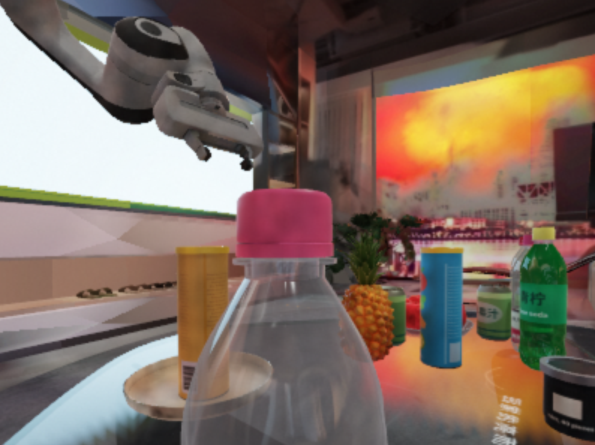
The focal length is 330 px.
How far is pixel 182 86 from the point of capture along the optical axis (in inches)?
22.51

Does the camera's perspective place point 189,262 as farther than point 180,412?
Yes

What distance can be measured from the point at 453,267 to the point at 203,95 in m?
0.511

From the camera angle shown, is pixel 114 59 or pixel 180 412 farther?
pixel 114 59

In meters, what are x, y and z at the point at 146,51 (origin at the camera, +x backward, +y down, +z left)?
(-0.564, -0.262, 0.237)

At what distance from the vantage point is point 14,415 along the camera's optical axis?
1.146m

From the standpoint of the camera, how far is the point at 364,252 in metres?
0.571

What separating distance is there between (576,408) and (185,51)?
2.423ft

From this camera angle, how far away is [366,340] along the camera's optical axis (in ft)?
1.769

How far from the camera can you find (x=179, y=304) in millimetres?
433

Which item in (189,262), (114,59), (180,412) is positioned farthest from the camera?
(114,59)

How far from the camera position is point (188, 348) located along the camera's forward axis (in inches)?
16.51

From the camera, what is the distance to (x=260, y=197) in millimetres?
94

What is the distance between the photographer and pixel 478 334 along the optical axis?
0.698 meters

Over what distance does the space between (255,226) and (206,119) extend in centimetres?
53.6

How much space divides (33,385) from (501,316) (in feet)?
5.911

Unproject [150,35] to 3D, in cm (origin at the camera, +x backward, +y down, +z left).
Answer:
(-56.8, -28.9, 23.0)

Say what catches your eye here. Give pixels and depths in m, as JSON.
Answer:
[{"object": "small black cup", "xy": [583, 406], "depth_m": 0.322}, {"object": "green soda bottle", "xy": [544, 261], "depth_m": 0.513}, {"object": "pineapple", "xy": [369, 310], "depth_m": 0.540}, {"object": "blue canister", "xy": [448, 348], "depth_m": 0.524}]
